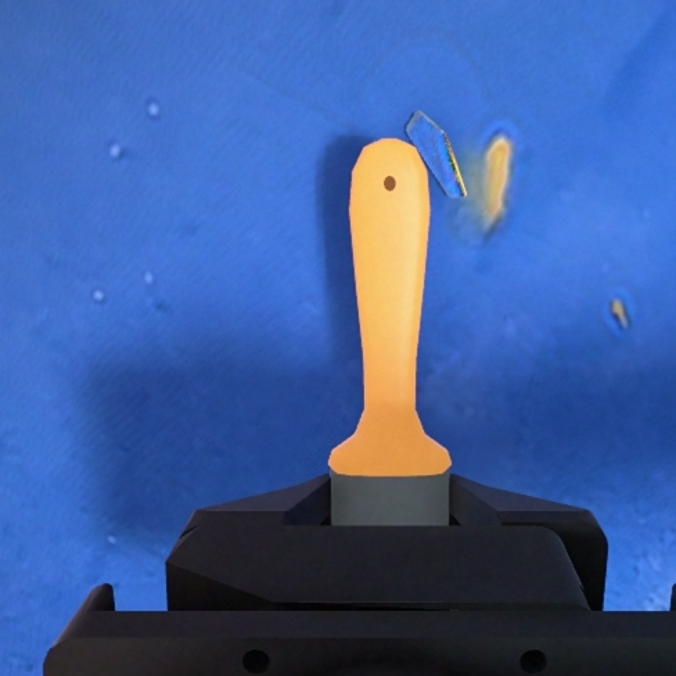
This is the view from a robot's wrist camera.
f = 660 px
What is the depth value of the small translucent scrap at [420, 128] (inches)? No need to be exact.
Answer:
8 inches
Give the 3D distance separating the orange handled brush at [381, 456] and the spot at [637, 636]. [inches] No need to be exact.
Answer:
4 inches
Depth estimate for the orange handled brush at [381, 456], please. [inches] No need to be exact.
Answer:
7 inches
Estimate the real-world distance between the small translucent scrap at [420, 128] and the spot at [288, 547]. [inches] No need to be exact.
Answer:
5 inches
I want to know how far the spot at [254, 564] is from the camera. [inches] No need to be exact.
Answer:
5 inches
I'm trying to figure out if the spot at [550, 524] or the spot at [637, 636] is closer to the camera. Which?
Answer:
The spot at [637, 636]
